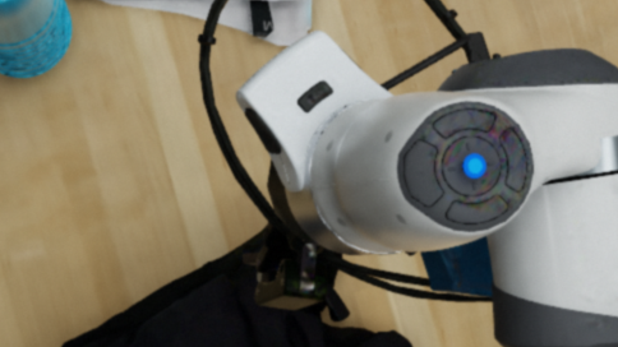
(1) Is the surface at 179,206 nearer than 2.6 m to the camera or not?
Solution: Yes.
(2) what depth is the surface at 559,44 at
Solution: 2.08 m.
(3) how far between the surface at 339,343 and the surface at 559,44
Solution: 0.28 m.
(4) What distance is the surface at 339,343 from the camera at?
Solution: 2.03 m.
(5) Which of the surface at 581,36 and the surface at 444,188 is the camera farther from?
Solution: The surface at 581,36.
